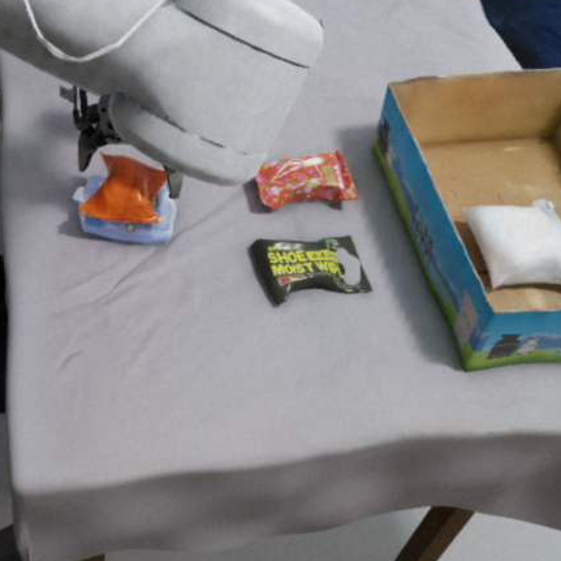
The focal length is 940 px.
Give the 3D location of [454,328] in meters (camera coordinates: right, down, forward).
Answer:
(0.188, 0.052, 1.034)

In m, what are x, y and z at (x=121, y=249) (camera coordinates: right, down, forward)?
(-0.178, -0.035, 1.040)

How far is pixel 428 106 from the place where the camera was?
116.2 centimetres

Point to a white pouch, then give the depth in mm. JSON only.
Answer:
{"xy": [518, 233], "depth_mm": 1073}

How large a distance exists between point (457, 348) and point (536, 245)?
14.9 centimetres

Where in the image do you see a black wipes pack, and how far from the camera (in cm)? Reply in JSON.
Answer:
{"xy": [288, 264], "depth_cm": 103.7}

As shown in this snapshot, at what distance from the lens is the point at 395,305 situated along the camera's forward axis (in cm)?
105.4

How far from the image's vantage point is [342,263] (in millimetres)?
1077

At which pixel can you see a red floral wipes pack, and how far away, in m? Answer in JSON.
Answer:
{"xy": [337, 182], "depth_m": 1.106}

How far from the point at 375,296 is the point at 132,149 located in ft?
1.138

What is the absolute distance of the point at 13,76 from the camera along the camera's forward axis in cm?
117.9

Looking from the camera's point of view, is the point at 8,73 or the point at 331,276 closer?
the point at 331,276

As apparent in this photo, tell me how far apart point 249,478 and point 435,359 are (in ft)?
0.778

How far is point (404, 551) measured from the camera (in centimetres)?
155.3

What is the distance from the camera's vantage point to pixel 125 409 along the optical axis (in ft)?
3.027

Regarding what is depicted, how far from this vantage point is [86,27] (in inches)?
19.81

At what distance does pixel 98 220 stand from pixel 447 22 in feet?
2.198

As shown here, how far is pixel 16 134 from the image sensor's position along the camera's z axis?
112.0cm

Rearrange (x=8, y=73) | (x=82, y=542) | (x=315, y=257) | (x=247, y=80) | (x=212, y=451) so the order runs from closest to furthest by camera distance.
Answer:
(x=247, y=80)
(x=212, y=451)
(x=82, y=542)
(x=315, y=257)
(x=8, y=73)

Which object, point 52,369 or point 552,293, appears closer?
point 52,369

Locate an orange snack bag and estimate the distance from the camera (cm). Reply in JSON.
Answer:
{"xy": [117, 198], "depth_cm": 99.9}
